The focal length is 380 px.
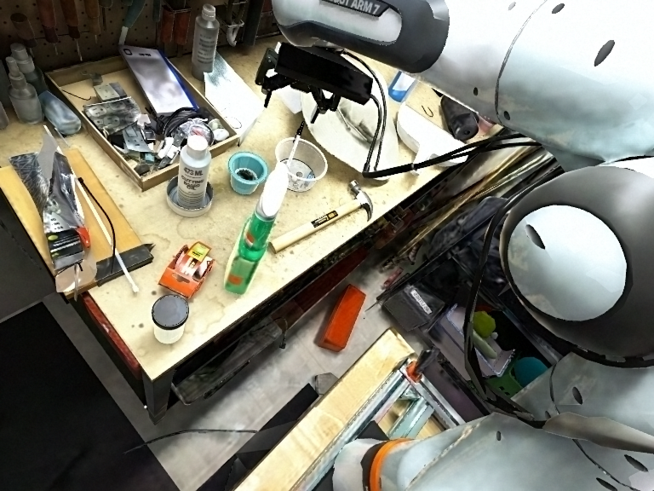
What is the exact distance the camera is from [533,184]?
0.285m

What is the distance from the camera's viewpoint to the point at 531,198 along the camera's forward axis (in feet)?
0.767

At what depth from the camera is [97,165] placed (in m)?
0.732

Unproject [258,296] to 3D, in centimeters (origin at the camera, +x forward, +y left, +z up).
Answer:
(72.7, 13.1, -9.7)

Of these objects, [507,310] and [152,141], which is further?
[507,310]

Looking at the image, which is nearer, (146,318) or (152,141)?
(146,318)

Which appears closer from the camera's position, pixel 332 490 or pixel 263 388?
pixel 332 490

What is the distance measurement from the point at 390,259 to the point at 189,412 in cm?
116.5

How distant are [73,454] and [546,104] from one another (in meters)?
1.587

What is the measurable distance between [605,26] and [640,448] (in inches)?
10.02

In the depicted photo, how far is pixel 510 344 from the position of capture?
165.0cm

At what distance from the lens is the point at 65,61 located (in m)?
0.768

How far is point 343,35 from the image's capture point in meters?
0.363

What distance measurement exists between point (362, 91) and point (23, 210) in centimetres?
58.2

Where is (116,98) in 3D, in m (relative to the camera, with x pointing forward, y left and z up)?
(0.776, 0.429, 0.299)

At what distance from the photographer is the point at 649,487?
258mm

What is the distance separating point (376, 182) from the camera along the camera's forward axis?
991 millimetres
